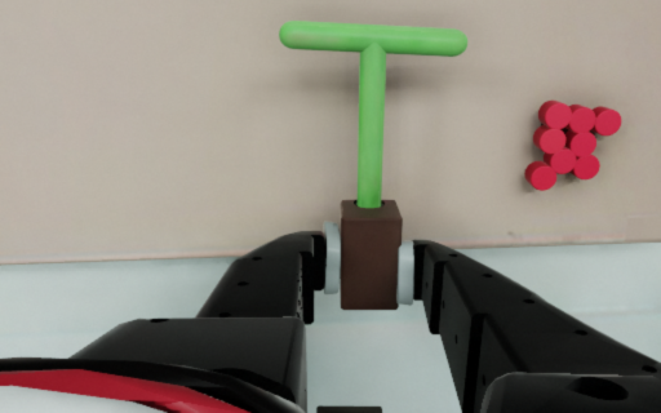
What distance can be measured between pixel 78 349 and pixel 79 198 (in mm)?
58

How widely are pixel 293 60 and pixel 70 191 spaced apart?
2.47 inches

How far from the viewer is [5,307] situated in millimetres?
167

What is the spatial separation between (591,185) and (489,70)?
38 mm

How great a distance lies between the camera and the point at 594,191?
0.447 ft

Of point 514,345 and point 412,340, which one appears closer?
point 514,345

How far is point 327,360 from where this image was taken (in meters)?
0.172

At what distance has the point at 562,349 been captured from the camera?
0.067 m

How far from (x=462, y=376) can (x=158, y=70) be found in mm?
92

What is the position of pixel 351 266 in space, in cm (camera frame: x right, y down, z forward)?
(0.4, 1.2, 10.9)

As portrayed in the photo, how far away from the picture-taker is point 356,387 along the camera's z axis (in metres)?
0.174

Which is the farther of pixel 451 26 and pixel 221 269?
pixel 221 269

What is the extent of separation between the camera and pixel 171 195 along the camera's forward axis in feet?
0.451

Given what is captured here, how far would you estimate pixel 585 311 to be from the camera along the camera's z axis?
16.5cm

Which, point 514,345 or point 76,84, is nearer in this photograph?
point 514,345

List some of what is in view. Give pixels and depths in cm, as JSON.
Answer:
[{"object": "red cylinder", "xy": [582, 124], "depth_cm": 12.6}]

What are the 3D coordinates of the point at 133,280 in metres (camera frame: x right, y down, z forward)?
(-0.057, 0.021, 0.164)

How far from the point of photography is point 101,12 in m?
0.124
